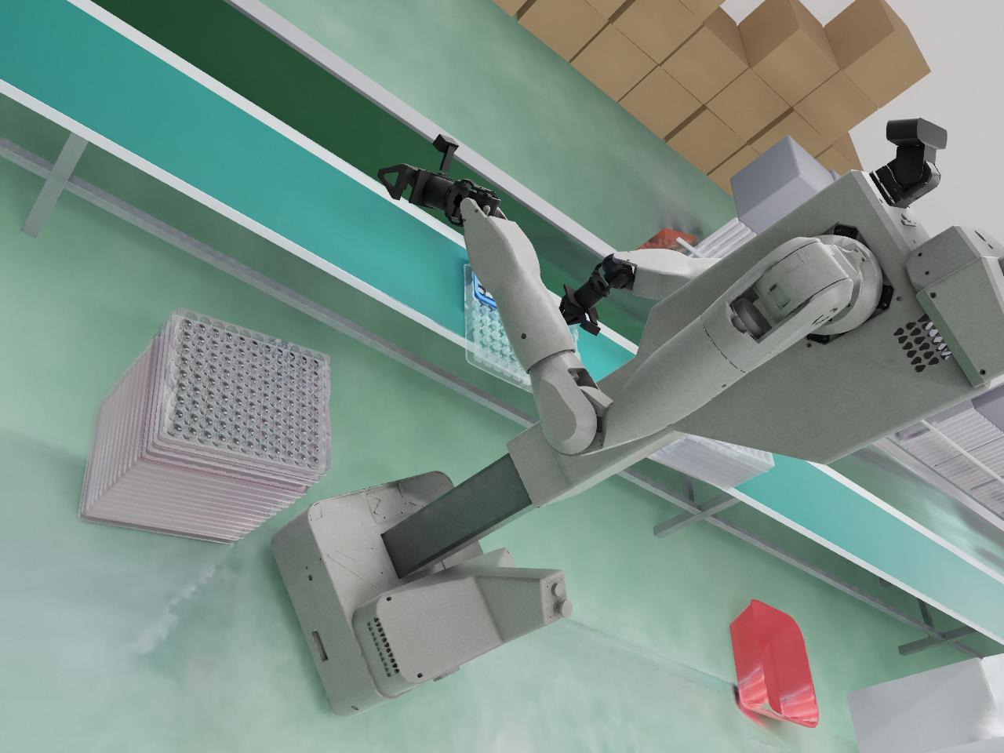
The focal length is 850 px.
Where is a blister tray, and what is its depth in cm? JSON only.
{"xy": [271, 407], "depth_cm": 185.8}
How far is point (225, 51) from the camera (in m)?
1.97
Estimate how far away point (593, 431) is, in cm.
139.9
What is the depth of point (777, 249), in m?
1.22
